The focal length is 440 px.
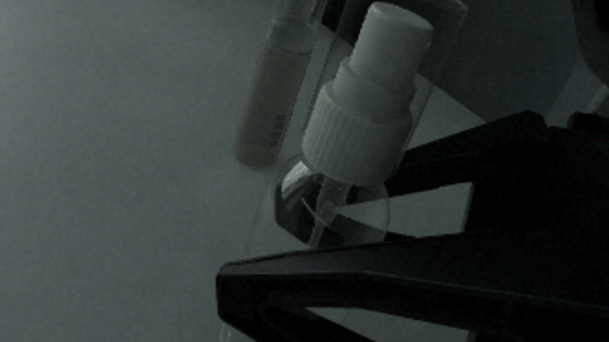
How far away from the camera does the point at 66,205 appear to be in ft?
0.808

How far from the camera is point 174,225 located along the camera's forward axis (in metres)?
0.250

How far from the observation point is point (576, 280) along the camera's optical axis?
0.210 feet

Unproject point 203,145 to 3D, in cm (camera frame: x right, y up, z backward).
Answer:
(-5.6, 2.0, -31.3)

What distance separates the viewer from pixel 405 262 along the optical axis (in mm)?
85

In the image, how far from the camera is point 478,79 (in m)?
1.799

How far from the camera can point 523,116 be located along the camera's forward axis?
0.118 m

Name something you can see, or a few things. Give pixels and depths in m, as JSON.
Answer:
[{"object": "clear bottle cover", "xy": [341, 127], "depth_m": 0.088}, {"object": "clear pump bottle", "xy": [302, 200], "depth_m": 0.099}]

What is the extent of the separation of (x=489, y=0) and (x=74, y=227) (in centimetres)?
188.6

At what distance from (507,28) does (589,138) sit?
183.5cm

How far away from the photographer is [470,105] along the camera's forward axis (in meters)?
1.851

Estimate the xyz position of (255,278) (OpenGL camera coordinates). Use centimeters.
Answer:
(-0.7, -2.2, -10.2)

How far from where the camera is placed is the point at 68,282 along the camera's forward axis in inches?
8.40
